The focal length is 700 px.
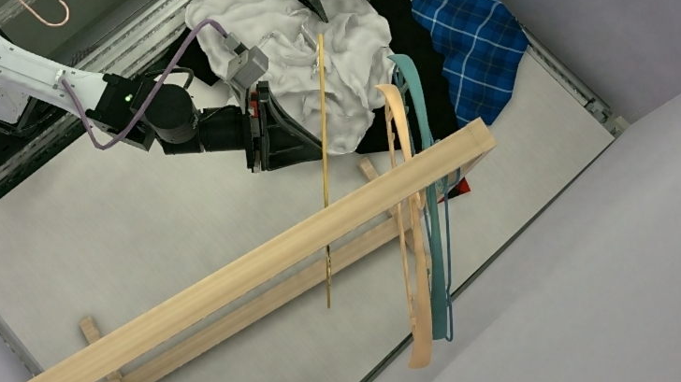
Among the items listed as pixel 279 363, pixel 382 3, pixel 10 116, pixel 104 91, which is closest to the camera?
pixel 104 91

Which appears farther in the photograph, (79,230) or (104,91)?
(79,230)

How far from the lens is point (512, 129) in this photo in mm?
1414

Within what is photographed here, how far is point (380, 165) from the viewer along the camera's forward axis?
4.528ft

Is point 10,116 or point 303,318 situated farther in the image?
point 303,318

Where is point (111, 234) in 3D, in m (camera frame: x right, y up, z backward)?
(-0.432, -0.083, -1.317)

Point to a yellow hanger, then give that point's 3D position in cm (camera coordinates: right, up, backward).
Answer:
(324, 168), at (-2.0, 2.7, -84.2)

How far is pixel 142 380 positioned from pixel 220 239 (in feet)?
0.938

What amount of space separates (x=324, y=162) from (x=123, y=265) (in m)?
0.630

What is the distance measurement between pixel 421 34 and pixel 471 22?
0.349ft

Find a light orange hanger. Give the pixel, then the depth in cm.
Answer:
[424, 320], 87.2 cm

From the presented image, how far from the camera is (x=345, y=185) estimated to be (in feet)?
4.486

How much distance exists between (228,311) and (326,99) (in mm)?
433

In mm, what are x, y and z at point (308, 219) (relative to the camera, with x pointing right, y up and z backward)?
(-34, -31, -743)

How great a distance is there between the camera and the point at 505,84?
1399 millimetres

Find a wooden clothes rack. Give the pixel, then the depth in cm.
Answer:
(88, 366), 69.7 cm

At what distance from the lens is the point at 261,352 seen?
50.82 inches

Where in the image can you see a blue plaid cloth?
(485, 25)

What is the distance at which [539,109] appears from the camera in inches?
56.18

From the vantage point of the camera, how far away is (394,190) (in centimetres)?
75.6

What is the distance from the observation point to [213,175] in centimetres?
135.4
